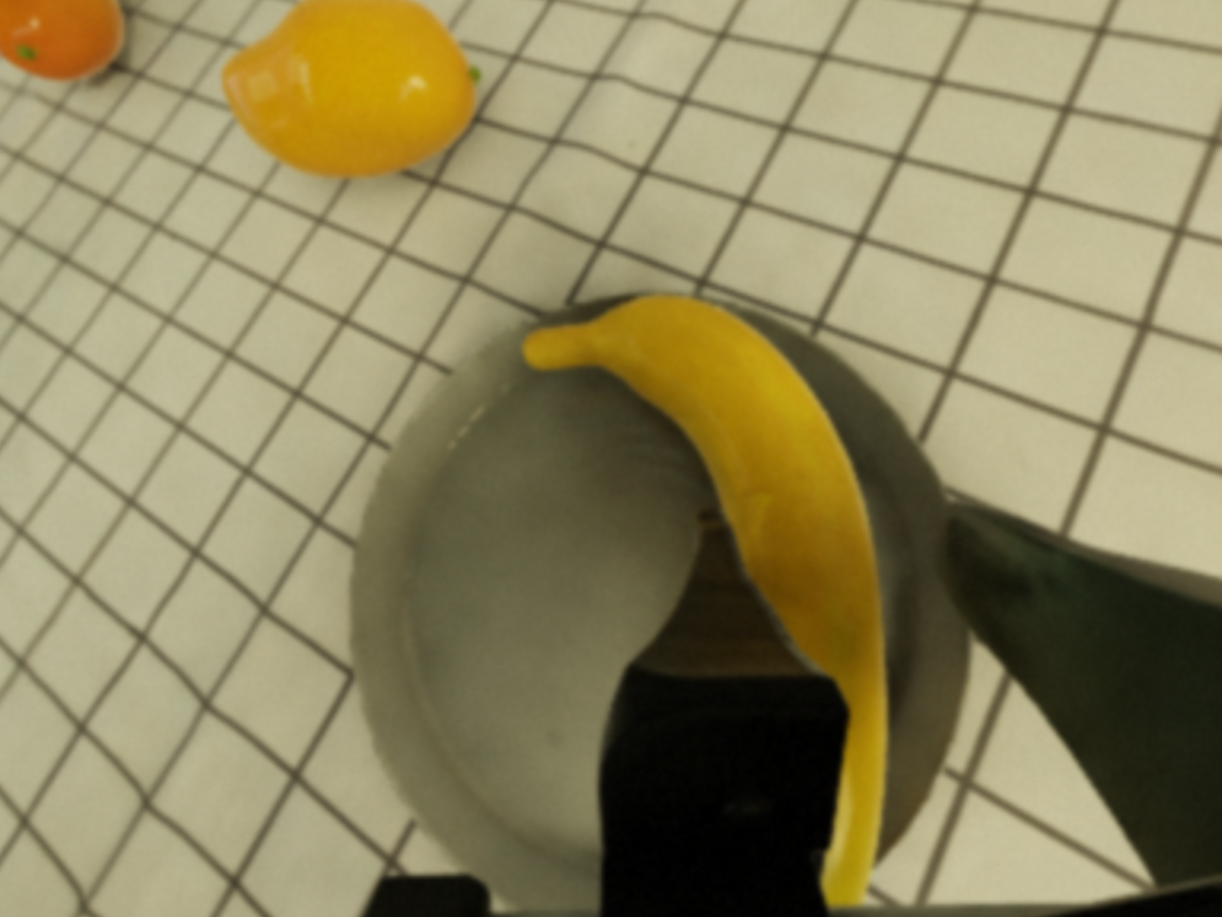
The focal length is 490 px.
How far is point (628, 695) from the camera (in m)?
0.048
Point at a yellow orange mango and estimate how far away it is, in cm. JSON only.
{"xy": [380, 65], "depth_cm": 19.1}
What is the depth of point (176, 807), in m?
0.184
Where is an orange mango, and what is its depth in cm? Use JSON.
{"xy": [42, 17], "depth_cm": 26.4}
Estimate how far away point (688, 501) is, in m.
0.167
